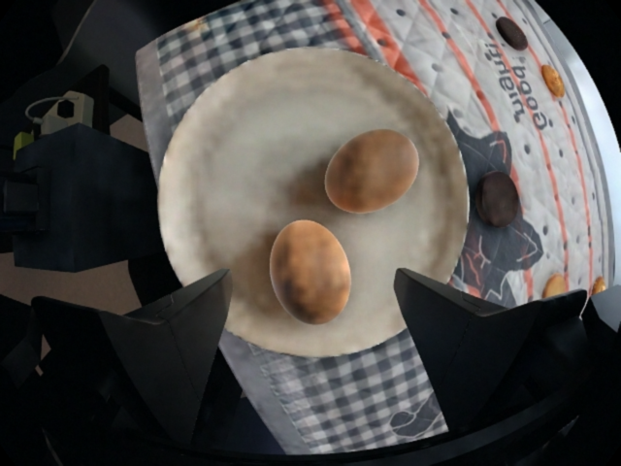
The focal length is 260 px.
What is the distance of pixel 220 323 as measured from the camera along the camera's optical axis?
9.1 centimetres

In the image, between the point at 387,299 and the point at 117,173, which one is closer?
the point at 387,299

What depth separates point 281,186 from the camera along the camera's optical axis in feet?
0.531

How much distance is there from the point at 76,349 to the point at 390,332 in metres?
0.155

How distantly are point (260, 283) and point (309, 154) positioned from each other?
0.089 meters

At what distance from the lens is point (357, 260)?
166mm

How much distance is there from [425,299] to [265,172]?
0.121 m

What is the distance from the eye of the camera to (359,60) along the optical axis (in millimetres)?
140

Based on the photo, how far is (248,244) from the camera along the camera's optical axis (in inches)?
6.41

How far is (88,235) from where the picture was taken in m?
0.187

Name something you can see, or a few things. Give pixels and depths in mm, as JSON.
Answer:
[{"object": "dark brown round cookie", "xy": [493, 203], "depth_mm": 162}, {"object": "swirled golden cookie", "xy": [548, 73], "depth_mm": 161}, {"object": "brown egg", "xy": [389, 158], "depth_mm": 120}]

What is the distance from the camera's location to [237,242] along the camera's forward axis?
16.2cm

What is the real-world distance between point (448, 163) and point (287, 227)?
11.4 centimetres

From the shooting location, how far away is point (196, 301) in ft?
0.238

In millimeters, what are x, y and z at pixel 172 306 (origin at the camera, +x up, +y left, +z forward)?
(-21, 40, 65)

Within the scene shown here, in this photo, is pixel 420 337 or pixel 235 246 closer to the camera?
pixel 420 337

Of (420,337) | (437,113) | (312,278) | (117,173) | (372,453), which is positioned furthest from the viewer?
(117,173)

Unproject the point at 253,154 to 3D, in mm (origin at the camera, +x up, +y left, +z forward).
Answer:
(51, 37, 160)
